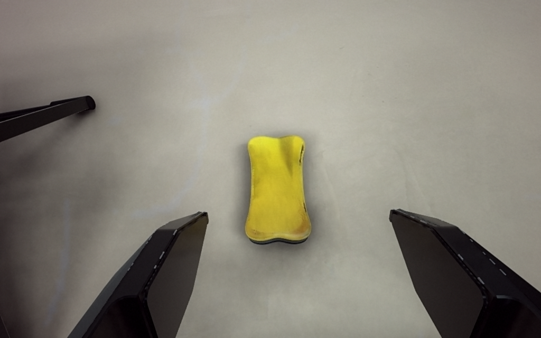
does the gripper need to shift right to line up with the spot at pixel (353, 28)
Return a boolean.
=> true
does the gripper need to shift right to line up with the spot at pixel (102, 125)
Return a boolean.
=> false
does the gripper need to shift right to line up with the spot at pixel (98, 244)
Return a boolean.
=> false
Which way, up or down in the wrist camera picture, should the jaws move so they point straight at the spot at pixel (353, 28)?
=> up
Is the spot at pixel (102, 125) beyond where the jaws end up after a 4 centimeters advance along their pointing direction? Return a boolean.
=> true
Homework: in the wrist camera image, how far above or below the gripper axis is the spot at pixel (98, 244)? (Unit: cm)
=> down 4.6 centimeters
